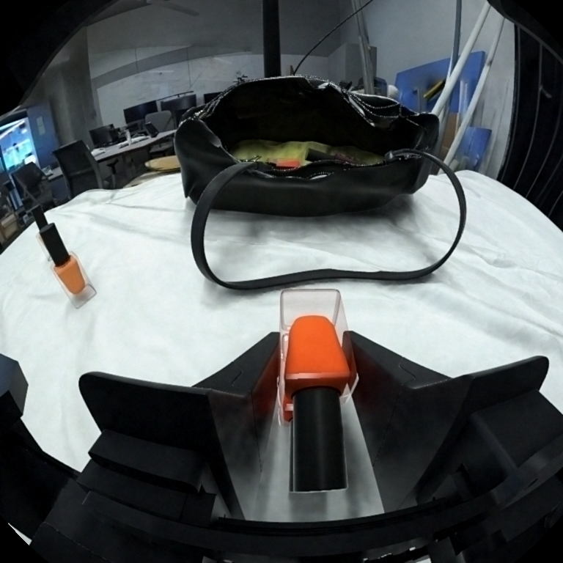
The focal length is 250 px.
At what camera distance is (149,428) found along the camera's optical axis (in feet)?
0.115

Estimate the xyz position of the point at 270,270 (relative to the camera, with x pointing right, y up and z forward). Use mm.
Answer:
(-9, 9, 216)

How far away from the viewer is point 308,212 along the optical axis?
0.277 meters

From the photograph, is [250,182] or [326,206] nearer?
[250,182]

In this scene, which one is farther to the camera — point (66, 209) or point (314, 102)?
point (66, 209)

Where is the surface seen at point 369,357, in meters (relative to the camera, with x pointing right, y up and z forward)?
(0.028, -0.024, 0.073)

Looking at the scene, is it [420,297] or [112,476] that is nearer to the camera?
[112,476]

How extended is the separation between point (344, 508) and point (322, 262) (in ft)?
0.591

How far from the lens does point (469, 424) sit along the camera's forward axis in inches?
1.26

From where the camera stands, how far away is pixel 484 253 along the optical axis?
236 millimetres

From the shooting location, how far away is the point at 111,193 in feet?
1.413

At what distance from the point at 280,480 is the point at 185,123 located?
0.283 m

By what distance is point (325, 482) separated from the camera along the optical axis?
0.054 metres

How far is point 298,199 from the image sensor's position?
0.257 meters

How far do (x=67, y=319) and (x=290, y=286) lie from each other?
0.205 metres

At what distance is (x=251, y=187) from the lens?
0.823ft

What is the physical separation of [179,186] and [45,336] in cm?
32.8
